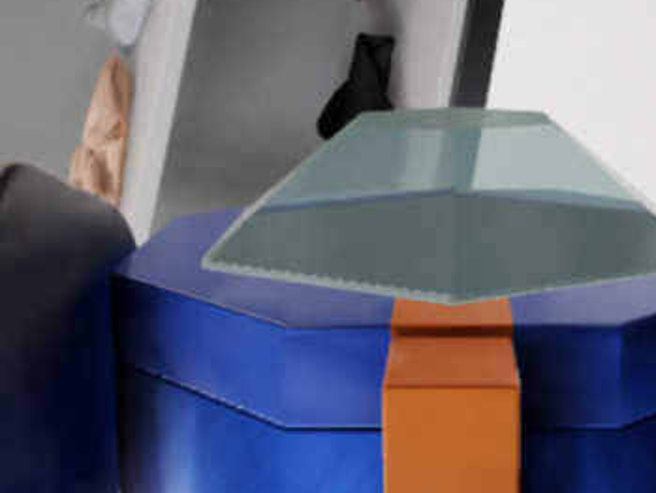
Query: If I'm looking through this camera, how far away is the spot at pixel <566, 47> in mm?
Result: 546 millimetres
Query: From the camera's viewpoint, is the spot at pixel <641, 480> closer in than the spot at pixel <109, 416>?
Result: Yes
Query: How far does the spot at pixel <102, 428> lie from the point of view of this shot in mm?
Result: 118 millimetres
